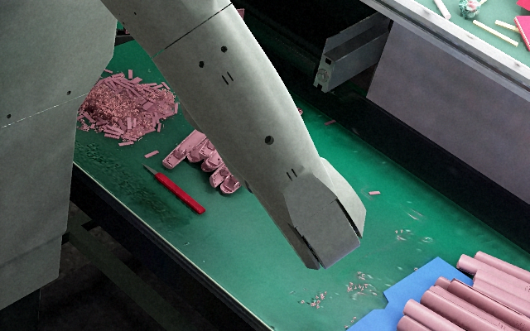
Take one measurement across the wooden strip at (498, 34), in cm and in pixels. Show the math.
Physical size ≈ 8.1 cm
Opposite edges: (473, 21), (517, 45)
Size in pixels = √((517 − 473)² + (45 − 21)²) = 50 px
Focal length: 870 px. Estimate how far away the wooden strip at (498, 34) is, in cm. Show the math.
Depth = focal length × physical size ÷ size in pixels = 870 × 8.1 ÷ 50 = 140.9 cm
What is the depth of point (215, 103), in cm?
98.0
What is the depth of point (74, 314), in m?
2.431
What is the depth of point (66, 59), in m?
1.240
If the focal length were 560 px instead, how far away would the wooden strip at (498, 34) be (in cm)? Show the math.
Depth = focal length × physical size ÷ size in pixels = 560 × 8.1 ÷ 50 = 90.7 cm
